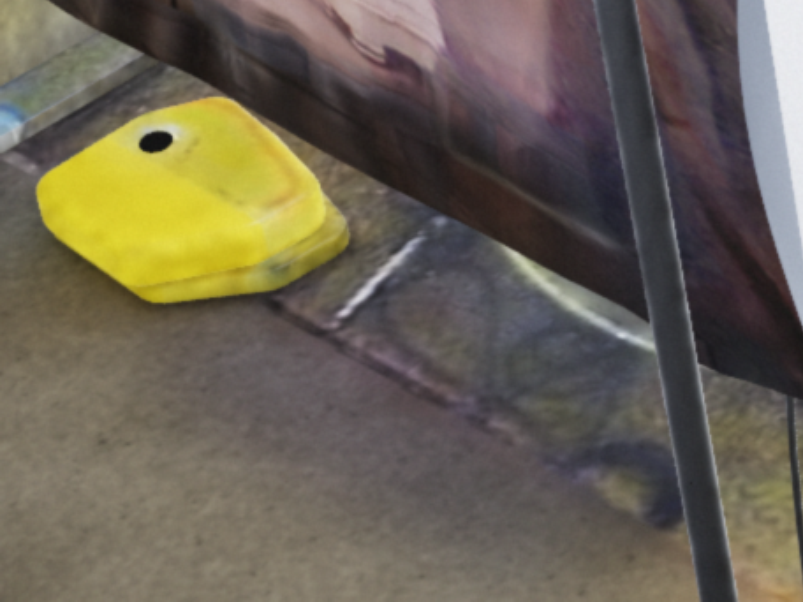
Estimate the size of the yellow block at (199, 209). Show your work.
Actual size ~ 21.4 cm
Edge pixels: (102, 269), (292, 152)
Size in the image = sqrt((292 - 102)**2 + (269 - 152)**2) = 223 px
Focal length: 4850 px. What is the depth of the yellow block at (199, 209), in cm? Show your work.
Depth = focal length * actual size / size in the image = 4850 * 21.4 / 223 = 465.4 cm
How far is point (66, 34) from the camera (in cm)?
497.7
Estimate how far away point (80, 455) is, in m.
4.479
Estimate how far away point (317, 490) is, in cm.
439.5
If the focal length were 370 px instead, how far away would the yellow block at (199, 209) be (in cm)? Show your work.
Depth = focal length * actual size / size in the image = 370 * 21.4 / 223 = 35.5 cm
